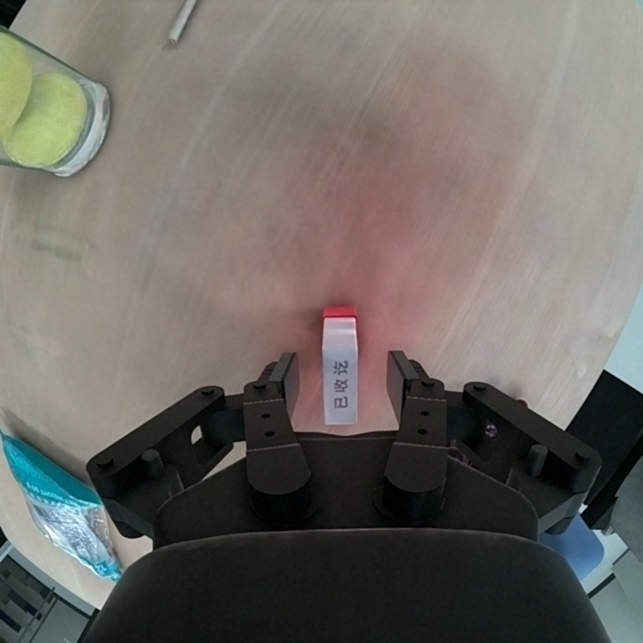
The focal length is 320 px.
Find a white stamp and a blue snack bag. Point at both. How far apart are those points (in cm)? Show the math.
White stamp: at (341, 340), depth ≈ 12.6 cm
Blue snack bag: at (73, 517), depth ≈ 21.9 cm
Gap across the image ≈ 34.6 cm
Depth gap = 21.9 − 12.6 = 9.3 cm
Total distance = √(gap across the image² + depth gap²) = √(34.6² + 9.3²) = 35.8 cm
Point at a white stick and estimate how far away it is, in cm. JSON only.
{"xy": [178, 27], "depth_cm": 12.7}
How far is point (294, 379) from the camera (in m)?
0.141
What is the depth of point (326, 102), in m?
0.148
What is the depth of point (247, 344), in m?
0.187
